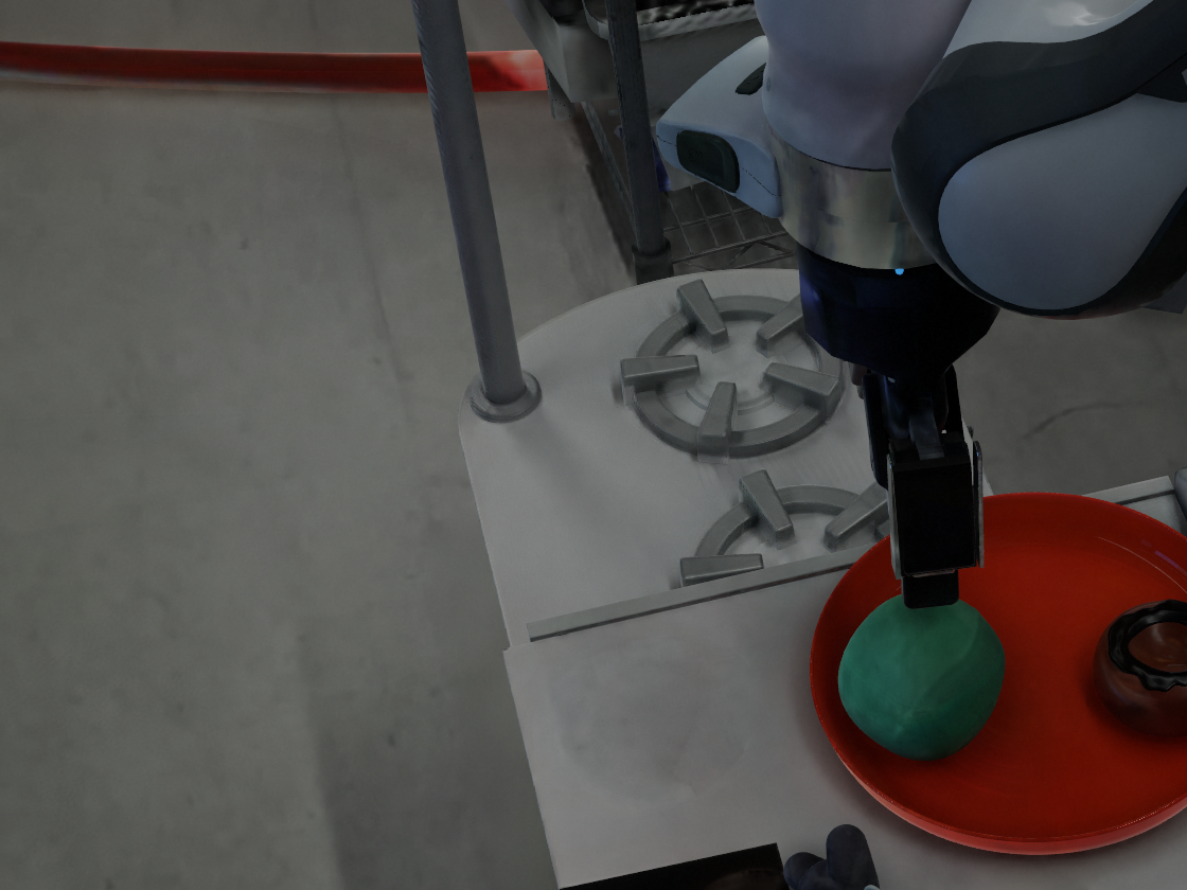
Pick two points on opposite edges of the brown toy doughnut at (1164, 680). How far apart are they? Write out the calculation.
Actual size ≈ 5.8 cm
Edge pixels: (1156, 600), (1177, 737)
Apparent size = sqrt((1177 - 1156)^2 + (737 - 600)^2) = 139 px
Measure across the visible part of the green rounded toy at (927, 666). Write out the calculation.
Actual size ≈ 6.7 cm
Edge pixels: (877, 742), (968, 605)
Apparent size = sqrt((968 - 877)^2 + (742 - 605)^2) = 164 px
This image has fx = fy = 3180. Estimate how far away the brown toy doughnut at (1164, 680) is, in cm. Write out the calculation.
Depth = focal length * actual size / apparent size = 3180 * 5.8 / 139 = 132.7 cm
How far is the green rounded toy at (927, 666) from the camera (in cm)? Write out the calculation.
Depth = focal length * actual size / apparent size = 3180 * 6.7 / 164 = 129.9 cm
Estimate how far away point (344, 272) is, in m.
2.727
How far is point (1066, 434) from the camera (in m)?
2.523
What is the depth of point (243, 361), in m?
2.665
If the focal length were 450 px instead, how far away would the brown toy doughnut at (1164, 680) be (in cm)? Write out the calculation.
Depth = focal length * actual size / apparent size = 450 * 5.8 / 139 = 18.8 cm
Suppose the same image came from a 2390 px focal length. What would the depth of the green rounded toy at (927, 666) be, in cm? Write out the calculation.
Depth = focal length * actual size / apparent size = 2390 * 6.7 / 164 = 97.6 cm
